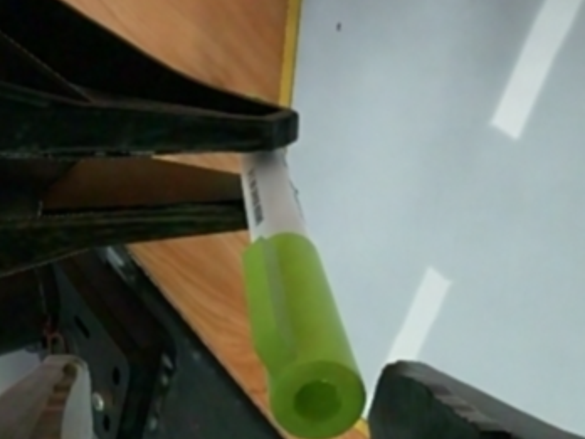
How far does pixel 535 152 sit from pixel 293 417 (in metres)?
0.184

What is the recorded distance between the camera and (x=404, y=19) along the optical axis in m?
0.304

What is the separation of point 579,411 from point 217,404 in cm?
20.1

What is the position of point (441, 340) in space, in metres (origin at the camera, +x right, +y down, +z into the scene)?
(0.049, 0.040, 0.319)

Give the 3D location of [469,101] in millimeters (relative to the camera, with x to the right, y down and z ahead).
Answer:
(53, -35, 290)

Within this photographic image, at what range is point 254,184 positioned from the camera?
175 mm

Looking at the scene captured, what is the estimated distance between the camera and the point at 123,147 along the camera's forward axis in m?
0.177

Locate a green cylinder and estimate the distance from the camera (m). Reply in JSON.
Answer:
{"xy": [315, 387], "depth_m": 0.113}

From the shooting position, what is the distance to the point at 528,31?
10.64 inches

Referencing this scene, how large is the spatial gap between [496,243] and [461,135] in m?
0.034

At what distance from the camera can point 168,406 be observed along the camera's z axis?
1.568 ft

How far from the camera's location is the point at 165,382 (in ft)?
1.560

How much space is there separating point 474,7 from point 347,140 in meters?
0.071

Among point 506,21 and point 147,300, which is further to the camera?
point 147,300

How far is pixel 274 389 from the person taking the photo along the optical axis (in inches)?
4.31

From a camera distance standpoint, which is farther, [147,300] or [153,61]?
[147,300]

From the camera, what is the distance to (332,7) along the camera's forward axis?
1.074ft
